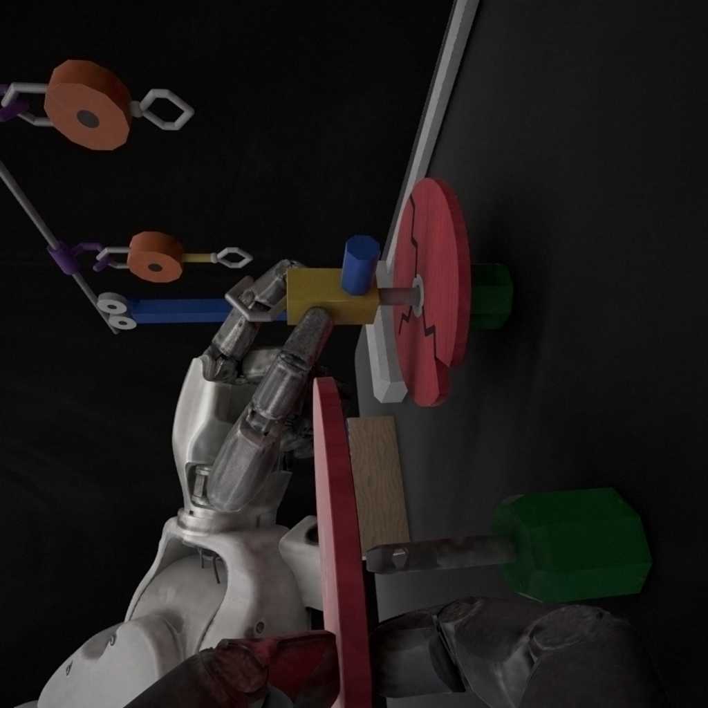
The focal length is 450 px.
Distance of point column 121, row 694 from the lens? Use cm. Digits only. -> 24.6
depth of the red disc at column 341, row 505
Use cm. Digits only. -> 10.3
Give me the depth of the pin at column 366, row 261. Use cm. Digits only. -> 21.4
I need the actual distance from the pin at column 366, row 261 to the orange cylinder at column 100, row 98, not the on-screen one. Use cm. Digits only. -> 19.3
Give an estimate of the distance between the red disc at column 341, row 505 and the cracked platter at column 435, row 331. Use cm. Digits only. -> 13.7
how far away is the orange cylinder at column 100, row 98 from the camera in this shot
Use cm. Digits only. -> 26.4
what is distance of point column 705, row 90 to the camera
Use cm. Digits only. -> 13.1
Check whether the distance from the camera to point column 296, row 627 is below 51 cm. -> Yes
